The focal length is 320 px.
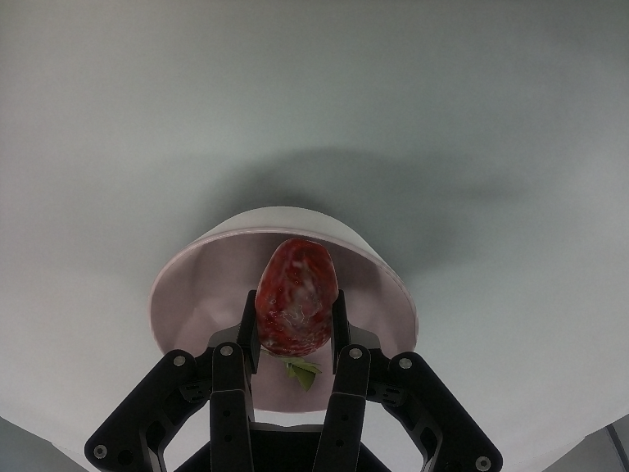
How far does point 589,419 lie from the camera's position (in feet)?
1.146

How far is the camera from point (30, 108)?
0.115 m

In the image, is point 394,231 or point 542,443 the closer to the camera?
point 394,231

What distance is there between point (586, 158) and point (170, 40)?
0.220 m

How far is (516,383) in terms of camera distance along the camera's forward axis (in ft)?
0.784

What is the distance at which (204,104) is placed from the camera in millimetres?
123

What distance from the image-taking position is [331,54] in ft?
0.373

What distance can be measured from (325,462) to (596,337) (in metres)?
0.311

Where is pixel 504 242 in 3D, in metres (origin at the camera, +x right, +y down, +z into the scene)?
(0.108, 0.003, 0.158)

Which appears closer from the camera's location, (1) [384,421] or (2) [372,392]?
(2) [372,392]

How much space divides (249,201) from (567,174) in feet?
0.567

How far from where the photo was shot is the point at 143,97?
4.72 inches

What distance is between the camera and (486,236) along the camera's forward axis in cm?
15.6

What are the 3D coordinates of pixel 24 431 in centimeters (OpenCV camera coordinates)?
(-103.9, 70.1, 64.1)

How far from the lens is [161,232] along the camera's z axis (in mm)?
155

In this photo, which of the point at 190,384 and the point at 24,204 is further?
the point at 24,204

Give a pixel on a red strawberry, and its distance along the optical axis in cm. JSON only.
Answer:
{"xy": [301, 324], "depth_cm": 13.5}

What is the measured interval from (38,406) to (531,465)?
3.106ft
